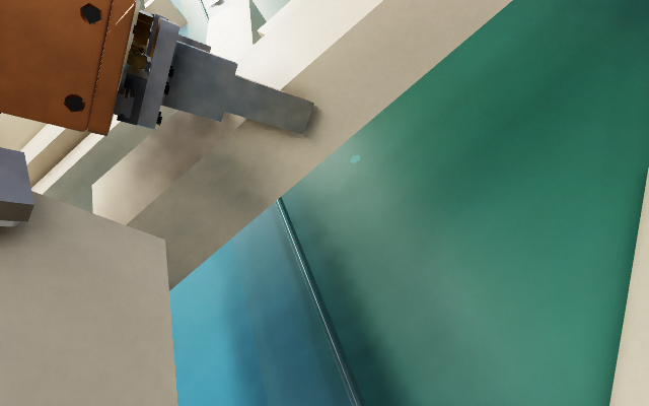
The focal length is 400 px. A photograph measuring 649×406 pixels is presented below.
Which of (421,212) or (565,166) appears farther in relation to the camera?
(421,212)

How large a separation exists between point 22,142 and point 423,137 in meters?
0.493

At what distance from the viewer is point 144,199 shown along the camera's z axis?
193 millimetres

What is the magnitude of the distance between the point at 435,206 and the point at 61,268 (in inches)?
8.02

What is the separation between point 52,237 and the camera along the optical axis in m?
0.084

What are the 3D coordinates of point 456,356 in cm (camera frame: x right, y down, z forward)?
(6.2, 7.2, 18.8)

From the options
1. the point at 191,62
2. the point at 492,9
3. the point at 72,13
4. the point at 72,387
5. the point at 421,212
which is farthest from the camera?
the point at 421,212

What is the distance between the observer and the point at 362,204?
277mm

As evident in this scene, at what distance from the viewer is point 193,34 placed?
29.30 inches

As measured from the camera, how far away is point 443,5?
0.667 ft

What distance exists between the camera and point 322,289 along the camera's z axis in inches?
9.93

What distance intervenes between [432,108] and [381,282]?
14.1cm

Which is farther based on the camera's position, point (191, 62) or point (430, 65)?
point (430, 65)

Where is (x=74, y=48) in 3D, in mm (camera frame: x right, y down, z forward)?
(-73, -45, 117)

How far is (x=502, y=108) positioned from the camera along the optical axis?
10.29 inches

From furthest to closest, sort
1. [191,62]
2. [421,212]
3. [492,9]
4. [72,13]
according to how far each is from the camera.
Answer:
[421,212] → [492,9] → [191,62] → [72,13]

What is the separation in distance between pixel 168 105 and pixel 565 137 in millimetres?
208

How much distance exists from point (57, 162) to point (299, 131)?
40.0cm

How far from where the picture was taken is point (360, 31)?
0.635ft

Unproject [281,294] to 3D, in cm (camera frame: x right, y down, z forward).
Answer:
(-2.8, 5.9, 25.8)

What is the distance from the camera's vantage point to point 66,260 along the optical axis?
0.082m

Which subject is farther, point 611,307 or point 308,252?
point 308,252
